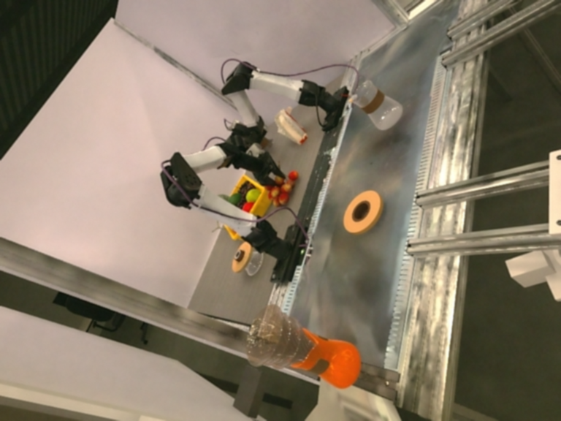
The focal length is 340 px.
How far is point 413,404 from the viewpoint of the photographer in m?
0.556

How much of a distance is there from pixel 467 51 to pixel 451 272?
56.9 cm

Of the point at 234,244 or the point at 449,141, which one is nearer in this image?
the point at 449,141

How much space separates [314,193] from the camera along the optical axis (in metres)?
1.153

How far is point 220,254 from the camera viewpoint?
1603mm

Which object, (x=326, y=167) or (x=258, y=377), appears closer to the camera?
(x=258, y=377)

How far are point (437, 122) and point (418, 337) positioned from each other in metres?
0.519

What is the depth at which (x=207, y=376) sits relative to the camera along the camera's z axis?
5.297ft

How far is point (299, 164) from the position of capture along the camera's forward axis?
1.382 meters

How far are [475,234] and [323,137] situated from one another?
82.0 centimetres

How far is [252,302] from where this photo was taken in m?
1.144

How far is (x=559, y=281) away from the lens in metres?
0.540

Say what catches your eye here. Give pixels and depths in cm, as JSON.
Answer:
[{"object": "translucent cylinder", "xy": [276, 336], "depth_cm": 64.9}, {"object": "wooden ring stand", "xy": [245, 255], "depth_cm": 121.4}, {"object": "colourless carafe", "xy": [377, 109], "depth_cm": 94.6}, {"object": "beige coffee filters", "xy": [283, 126], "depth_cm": 145.0}]

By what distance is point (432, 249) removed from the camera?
633 mm

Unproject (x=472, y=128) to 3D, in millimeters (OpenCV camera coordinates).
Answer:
(418, -179, 737)

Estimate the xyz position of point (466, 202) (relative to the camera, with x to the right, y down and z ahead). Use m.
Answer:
(0.363, -0.016, 0.661)

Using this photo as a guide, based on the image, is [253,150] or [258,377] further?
[253,150]

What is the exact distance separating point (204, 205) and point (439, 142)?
62.4 cm
